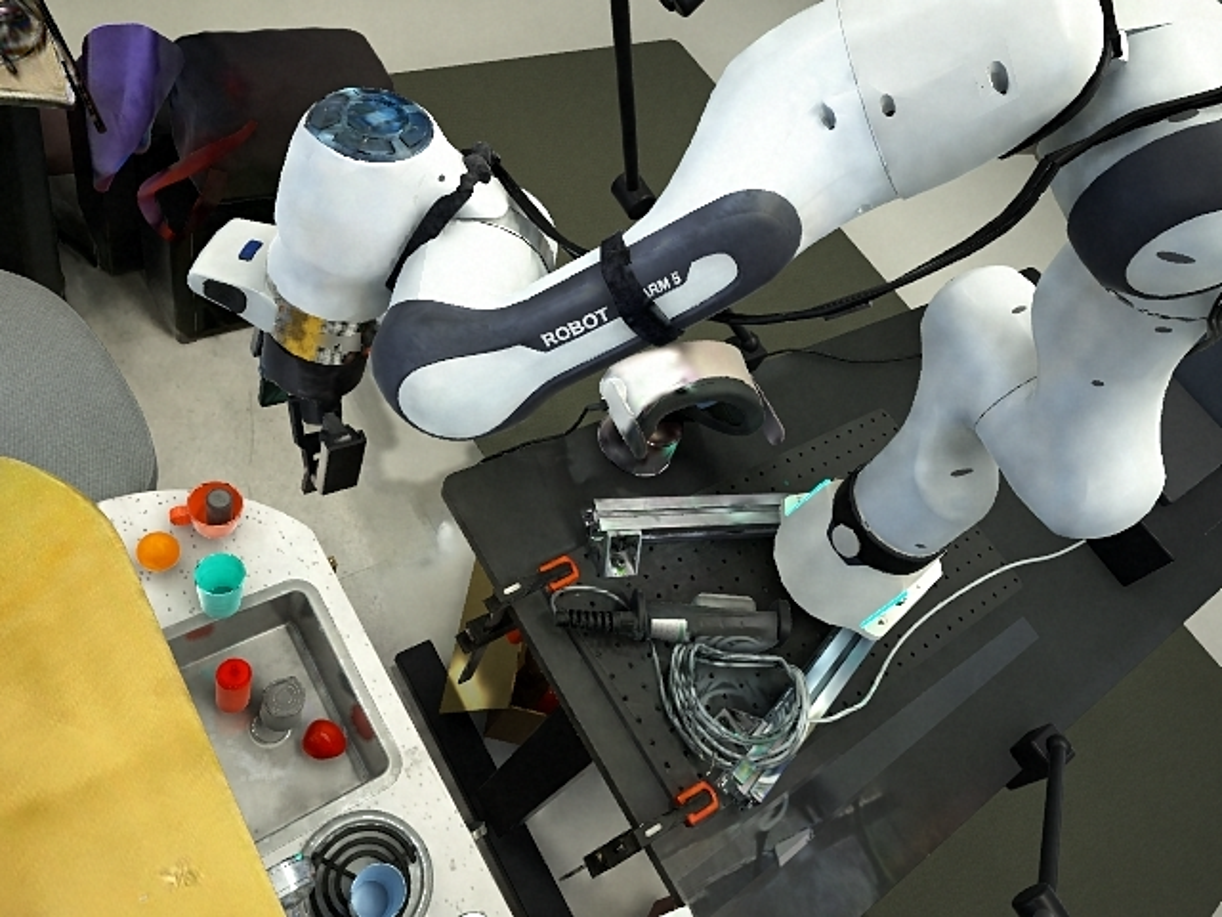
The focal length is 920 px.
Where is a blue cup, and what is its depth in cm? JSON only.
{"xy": [380, 885], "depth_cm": 87.4}
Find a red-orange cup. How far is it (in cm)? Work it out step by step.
Location: (182, 512)
Endpoints: (187, 498), (238, 518)
Span in the image = √((238 − 187)² + (518 − 498)²) = 55 px
True span ≈ 6.1 cm
Distance = focal length × true span / span in the image = 920 × 6.1 / 55 = 102.0 cm
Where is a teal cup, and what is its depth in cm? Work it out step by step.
Location: (210, 579)
Endpoints: (220, 552), (220, 618)
Span in the image = 618 − 552 = 66 px
True span ≈ 7.2 cm
Distance = focal length × true span / span in the image = 920 × 7.2 / 66 = 100.4 cm
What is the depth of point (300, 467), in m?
1.713
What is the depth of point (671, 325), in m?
0.491
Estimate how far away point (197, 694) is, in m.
0.988
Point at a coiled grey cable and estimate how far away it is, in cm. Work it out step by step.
Location: (676, 658)
Endpoints: (666, 697), (809, 722)
Span in the image = √((809 − 666)² + (722 − 697)²) = 145 px
True span ≈ 14.6 cm
Distance = focal length × true span / span in the image = 920 × 14.6 / 145 = 92.6 cm
